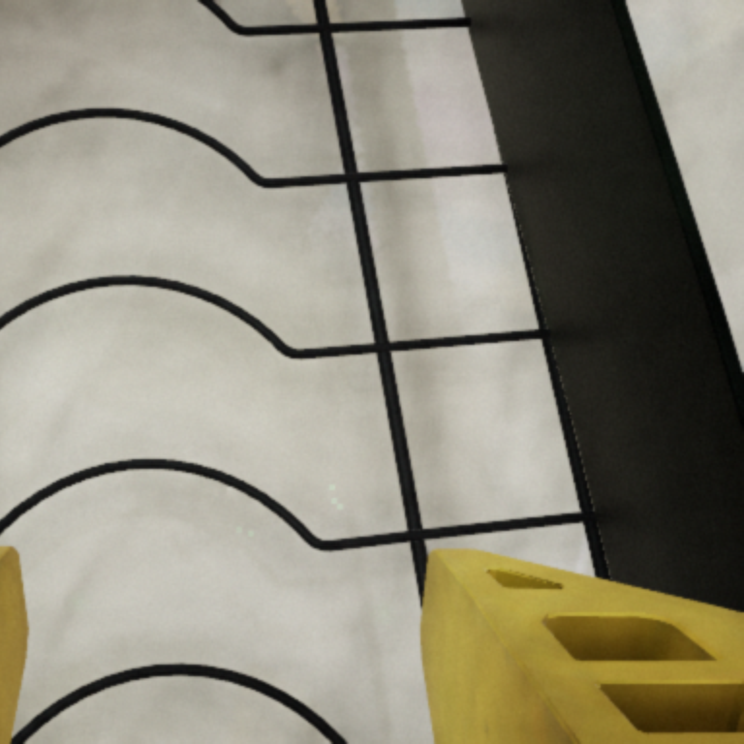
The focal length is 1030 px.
Which way should you move, and how far in each direction, so you point directly at the black dish rack located at (574,78)? Tell me briefly.

2.3 inches to the right and 1.3 inches up should do it.

Which way should you move, and how far in each direction, so you point directly at the spot at pixel (547,64)? Tell me briefly.

2.2 inches to the right and 1.3 inches up should do it.

Which way should you move, and how far in each direction, so you point directly at the spot at pixel (700,62)? Tell me briefly.

4.5 inches to the right and 0.8 inches up should do it.

Does the spot at pixel (493,310) appear on the left or right relative to the tool tip? Tell me briefly.

That's right.

How far does the arm still need to advance before the fingertips are even with the black dish rack located at (574,78)? Tell me briefly.

It's 3.6 inches.

